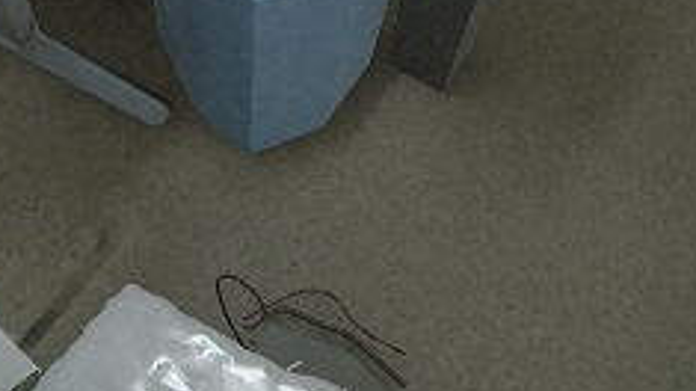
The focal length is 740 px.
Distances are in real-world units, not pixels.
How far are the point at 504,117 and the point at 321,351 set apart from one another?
25.96 inches

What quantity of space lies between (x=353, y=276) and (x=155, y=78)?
58.2 cm

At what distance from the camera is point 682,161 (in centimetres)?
157.3

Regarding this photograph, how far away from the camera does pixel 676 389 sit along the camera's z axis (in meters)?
1.325

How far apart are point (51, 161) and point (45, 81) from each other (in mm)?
186

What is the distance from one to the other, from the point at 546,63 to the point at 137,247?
0.967 meters

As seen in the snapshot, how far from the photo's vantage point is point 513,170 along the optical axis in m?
1.516

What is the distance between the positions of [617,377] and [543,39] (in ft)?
2.578

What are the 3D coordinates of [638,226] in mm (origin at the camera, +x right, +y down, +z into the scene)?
(595, 64, 1483)

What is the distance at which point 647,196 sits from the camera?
1.520 metres

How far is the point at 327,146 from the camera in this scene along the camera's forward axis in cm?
149.6

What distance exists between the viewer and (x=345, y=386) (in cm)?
123.9

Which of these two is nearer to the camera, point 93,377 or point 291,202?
point 93,377

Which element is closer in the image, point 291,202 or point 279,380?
point 279,380

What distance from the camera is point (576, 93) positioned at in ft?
5.349

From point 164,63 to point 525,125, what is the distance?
76.8cm

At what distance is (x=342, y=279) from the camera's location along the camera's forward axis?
136.2cm

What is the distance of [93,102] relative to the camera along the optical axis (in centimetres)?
148.8

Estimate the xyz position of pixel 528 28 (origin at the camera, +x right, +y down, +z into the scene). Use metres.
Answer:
(0.420, -0.387, 1.707)

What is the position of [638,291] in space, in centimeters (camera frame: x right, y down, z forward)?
(56.8, 18.8, 141.3)
